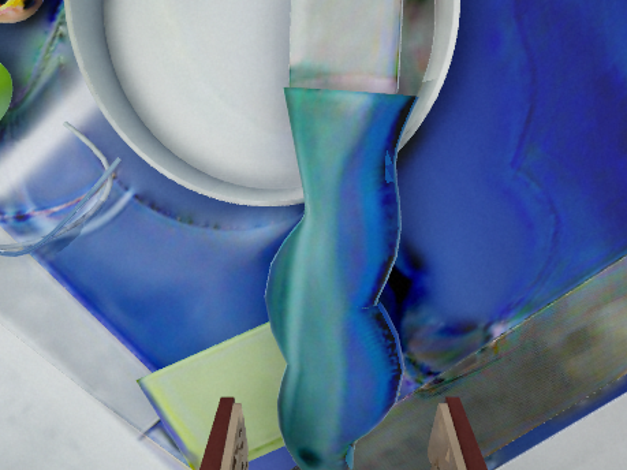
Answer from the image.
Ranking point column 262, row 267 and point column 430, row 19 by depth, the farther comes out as point column 262, row 267.
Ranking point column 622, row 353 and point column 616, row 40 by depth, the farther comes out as point column 622, row 353.
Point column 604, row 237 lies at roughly 5.5 in from the camera.
